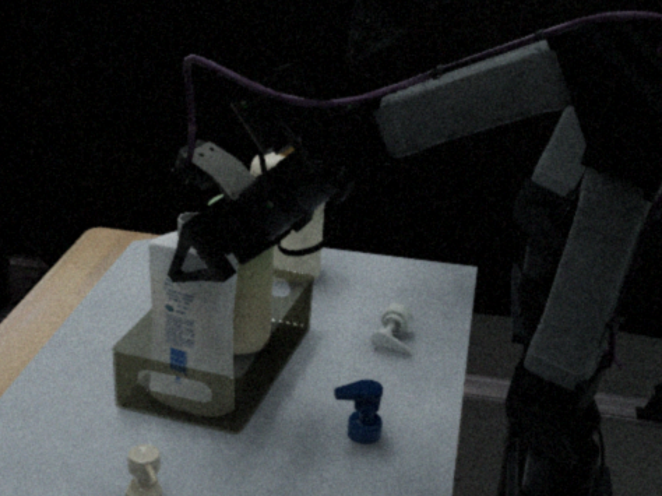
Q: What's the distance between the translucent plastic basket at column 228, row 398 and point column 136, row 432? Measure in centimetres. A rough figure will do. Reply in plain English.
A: Close to 11 cm.
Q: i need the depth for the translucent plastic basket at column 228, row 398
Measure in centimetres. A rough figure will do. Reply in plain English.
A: 110 cm, roughly.
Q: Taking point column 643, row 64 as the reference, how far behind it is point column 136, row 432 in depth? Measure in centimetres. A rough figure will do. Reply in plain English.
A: Point column 136, row 432 sits 28 cm further back.
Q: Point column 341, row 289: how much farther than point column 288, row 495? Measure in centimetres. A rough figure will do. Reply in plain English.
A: Depth difference is 40 cm.
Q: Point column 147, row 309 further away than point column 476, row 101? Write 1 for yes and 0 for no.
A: 1
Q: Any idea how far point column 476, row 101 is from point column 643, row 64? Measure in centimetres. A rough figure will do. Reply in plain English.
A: 13 cm or so.
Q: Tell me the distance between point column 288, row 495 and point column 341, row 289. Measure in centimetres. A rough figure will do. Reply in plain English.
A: roughly 44 cm
